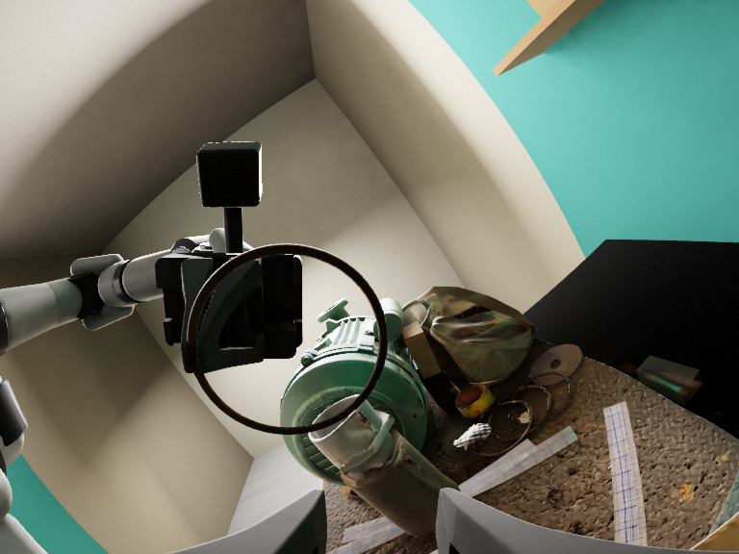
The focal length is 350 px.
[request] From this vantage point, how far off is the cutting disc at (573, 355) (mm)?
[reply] around 426 millimeters
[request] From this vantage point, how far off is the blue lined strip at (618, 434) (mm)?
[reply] around 266 millimeters
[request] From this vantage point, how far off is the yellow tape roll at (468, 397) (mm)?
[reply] around 504 millimeters
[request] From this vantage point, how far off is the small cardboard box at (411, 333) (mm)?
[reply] around 497 millimeters
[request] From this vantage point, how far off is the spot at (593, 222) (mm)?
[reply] around 1068 millimeters
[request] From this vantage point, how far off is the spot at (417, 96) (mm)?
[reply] around 1669 millimeters
